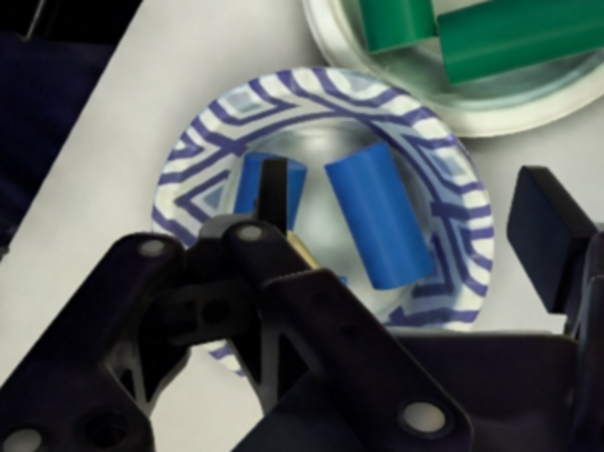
far object the spot at (533, 257) vs the blue cylinder seen at (372, 167) ... The blue cylinder seen at (372, 167).
the spot at (29, 69) distance from viewpoint ... 114 cm.
distance between the green cylinder seen at (523, 35) and the blue cylinder seen at (372, 167) ... 8 cm.
